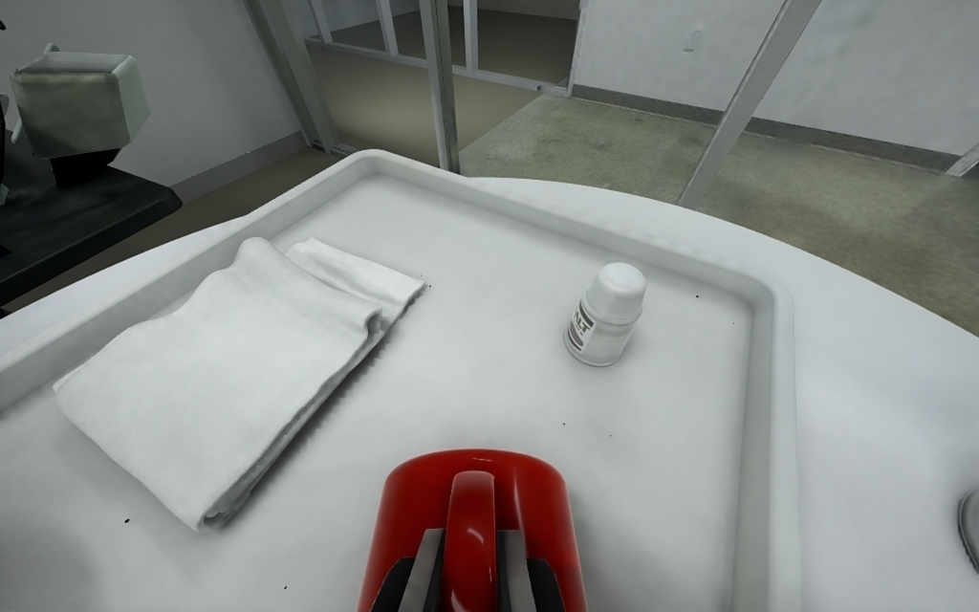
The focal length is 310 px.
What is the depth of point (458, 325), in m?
0.244
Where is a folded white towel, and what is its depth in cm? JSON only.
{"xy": [208, 411], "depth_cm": 17.9}
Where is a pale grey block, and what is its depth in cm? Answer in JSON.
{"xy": [65, 96], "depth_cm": 34.5}
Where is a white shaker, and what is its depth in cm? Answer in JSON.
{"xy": [585, 335], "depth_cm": 20.6}
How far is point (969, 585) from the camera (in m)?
0.153
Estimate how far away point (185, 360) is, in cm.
19.5
